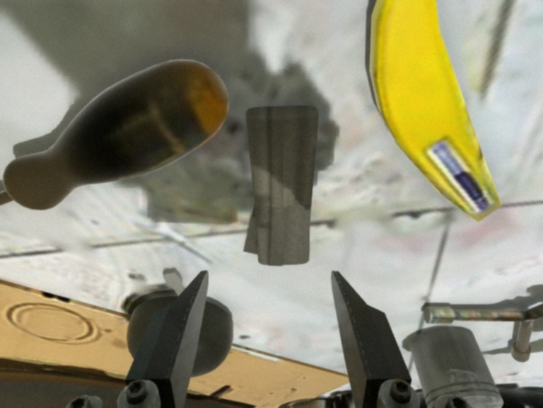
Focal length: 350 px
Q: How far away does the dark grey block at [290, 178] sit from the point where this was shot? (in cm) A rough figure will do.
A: The dark grey block at [290, 178] lies at roughly 17 centimetres from the camera.
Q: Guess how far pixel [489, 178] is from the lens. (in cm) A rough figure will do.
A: In camera coordinates, pixel [489, 178] has a depth of 17 centimetres.
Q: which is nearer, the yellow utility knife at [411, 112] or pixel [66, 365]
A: Out of the yellow utility knife at [411, 112] and pixel [66, 365], closest to the camera is the yellow utility knife at [411, 112].
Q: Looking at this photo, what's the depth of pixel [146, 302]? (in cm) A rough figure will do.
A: The scene depth at pixel [146, 302] is 25 centimetres.
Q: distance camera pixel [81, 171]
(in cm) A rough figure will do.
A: The distance from the camera to pixel [81, 171] comes out to 14 centimetres.
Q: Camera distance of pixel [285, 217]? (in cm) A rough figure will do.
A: Pixel [285, 217] appears at a camera distance of 19 centimetres.
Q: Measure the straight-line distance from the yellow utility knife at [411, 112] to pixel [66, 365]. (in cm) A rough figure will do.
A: From the yellow utility knife at [411, 112] to pixel [66, 365] it is 36 centimetres.
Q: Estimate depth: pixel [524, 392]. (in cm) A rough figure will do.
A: Looking through the camera, pixel [524, 392] is about 40 centimetres away.
